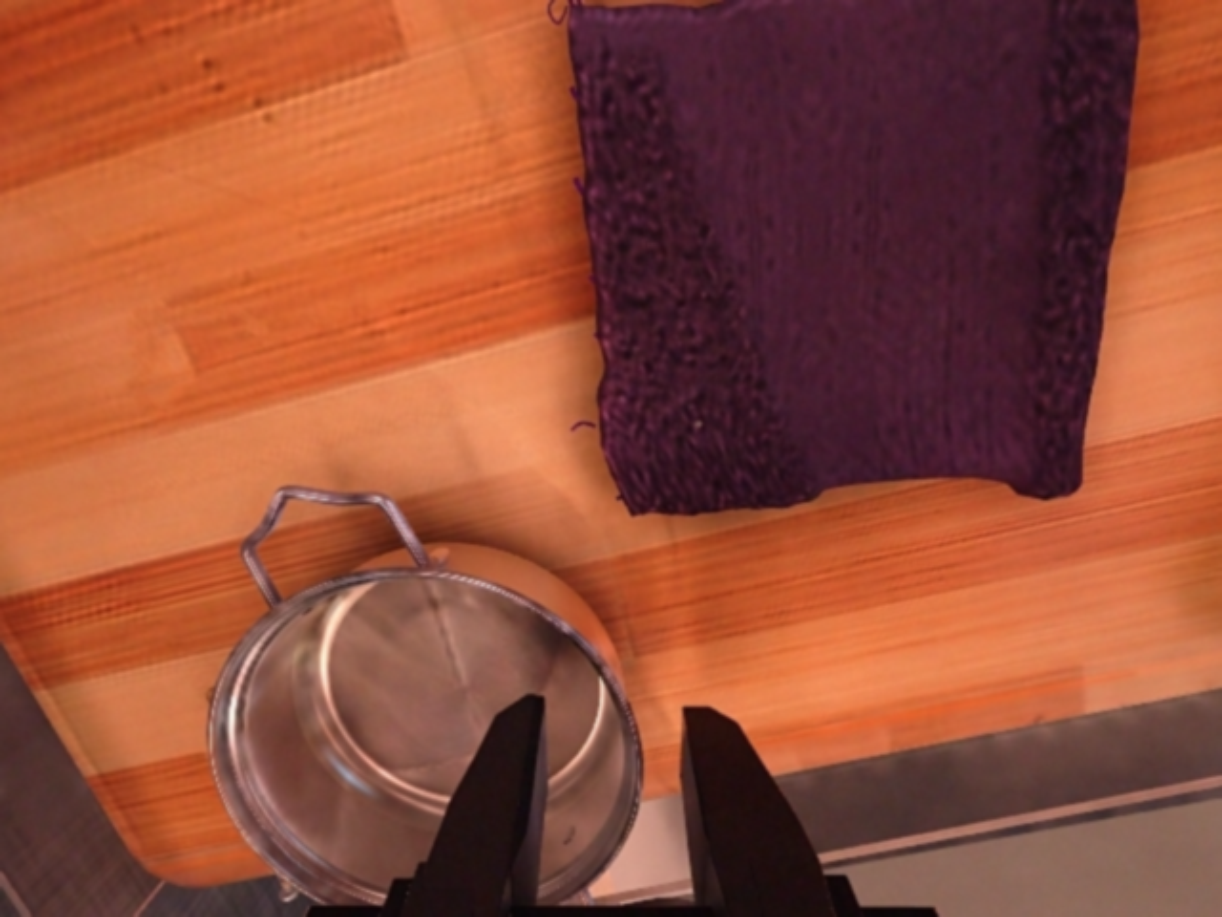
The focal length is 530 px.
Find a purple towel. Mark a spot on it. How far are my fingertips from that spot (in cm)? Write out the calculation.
Where the fingertips would meet: pixel (616, 746), depth: about 12.3 cm
Purple towel: pixel (778, 167), depth: about 10.4 cm
Ahead = object depth - fingertip depth = 10.4 - 12.3 = -1.9 cm
Right of the fingertips: about 3.1 cm
Down from the fingertips: about -12.3 cm
Distance = sqrt(ahead^2 + right^2 + down^2) = sqrt((-1.9)^2 + 3.1^2 + (-12.3)^2) = 12.8 cm
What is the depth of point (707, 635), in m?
0.143
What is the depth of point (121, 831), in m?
0.166
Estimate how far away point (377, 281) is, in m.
0.123
